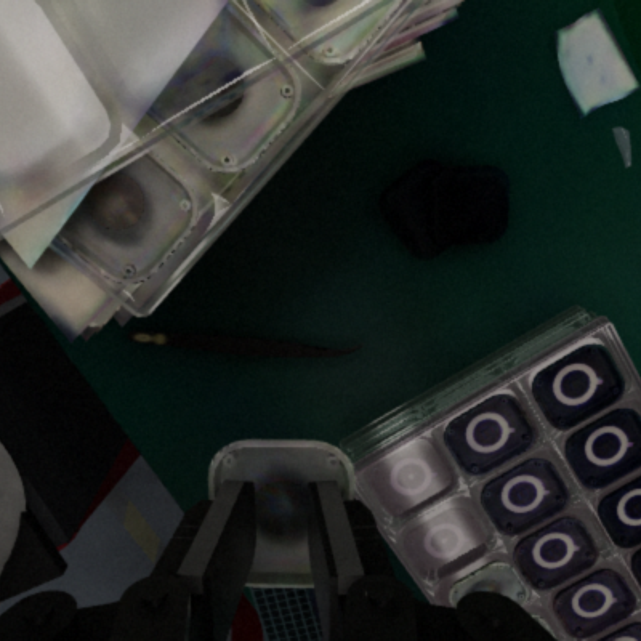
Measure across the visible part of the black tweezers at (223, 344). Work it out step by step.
True size ≈ 12.8 cm
Endpoints: (128, 339), (353, 352)
Size in pixels = sqrt((353 - 128)^2 + (352 - 339)^2) = 225 px
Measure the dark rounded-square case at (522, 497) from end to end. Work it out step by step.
True size ≈ 4.4 cm
Endpoints: (488, 517), (560, 476)
Size in pixels = sqrt((560 - 488)^2 + (517 - 476)^2) = 83 px
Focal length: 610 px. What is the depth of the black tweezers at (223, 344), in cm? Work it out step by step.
Depth = focal length * true size / size in pixels = 610 * 12.8 / 225 = 34.7 cm
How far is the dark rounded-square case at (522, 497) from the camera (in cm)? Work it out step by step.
Depth = focal length * true size / size in pixels = 610 * 4.4 / 83 = 32.3 cm
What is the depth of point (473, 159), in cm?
32.9
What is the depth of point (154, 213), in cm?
17.3
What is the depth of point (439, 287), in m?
0.348
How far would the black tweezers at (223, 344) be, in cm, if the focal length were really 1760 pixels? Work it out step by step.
Depth = focal length * true size / size in pixels = 1760 * 12.8 / 225 = 100.1 cm
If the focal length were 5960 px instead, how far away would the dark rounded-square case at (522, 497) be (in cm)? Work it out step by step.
Depth = focal length * true size / size in pixels = 5960 * 4.4 / 83 = 316.0 cm
